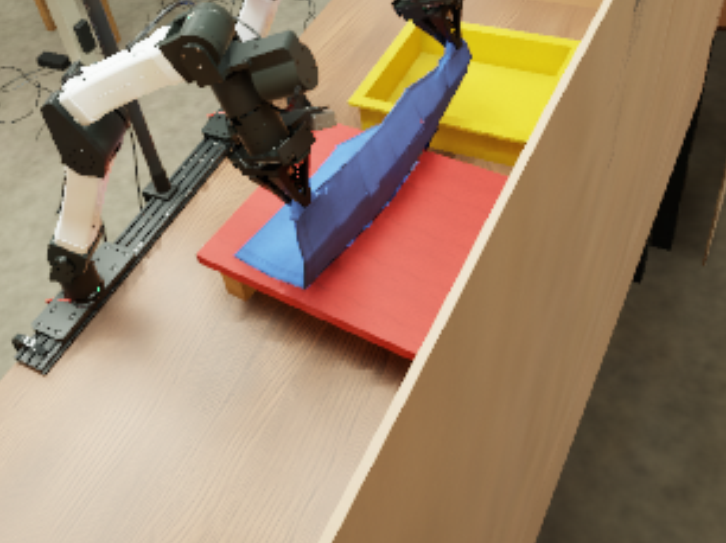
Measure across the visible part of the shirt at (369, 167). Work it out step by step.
Physical span ≈ 46.6 cm
Endpoints: (268, 275), (469, 64)
Span in the image = √((469 − 268)² + (275 − 64)²) = 291 px
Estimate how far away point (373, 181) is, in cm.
124.5
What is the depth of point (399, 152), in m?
1.285
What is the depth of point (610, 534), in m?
1.755
